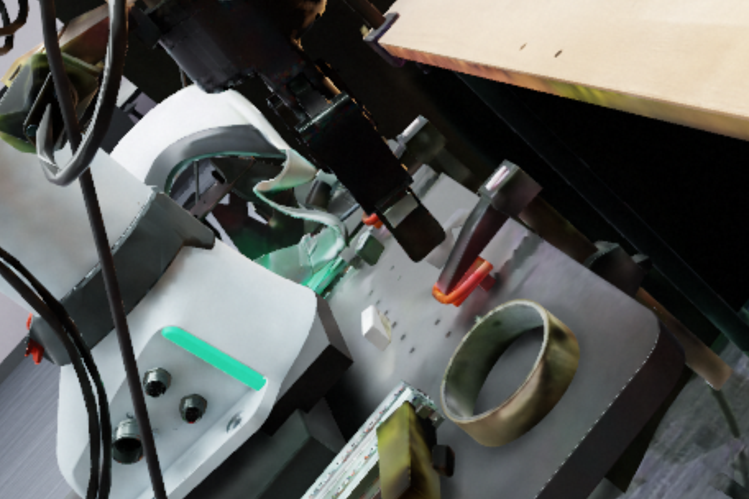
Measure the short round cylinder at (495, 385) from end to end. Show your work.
Physical span ~ 8.0 cm
Opposite edges: (460, 428), (553, 315)
Apparent span = sqrt((553 - 460)**2 + (428 - 315)**2) = 146 px
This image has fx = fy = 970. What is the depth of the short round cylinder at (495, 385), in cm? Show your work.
Depth = focal length * physical span / apparent span = 970 * 8.0 / 146 = 53.2 cm
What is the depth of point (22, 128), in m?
0.363
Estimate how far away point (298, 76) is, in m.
0.442
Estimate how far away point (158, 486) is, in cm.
37.9
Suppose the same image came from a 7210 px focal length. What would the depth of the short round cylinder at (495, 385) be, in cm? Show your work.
Depth = focal length * physical span / apparent span = 7210 * 8.0 / 146 = 395.1 cm
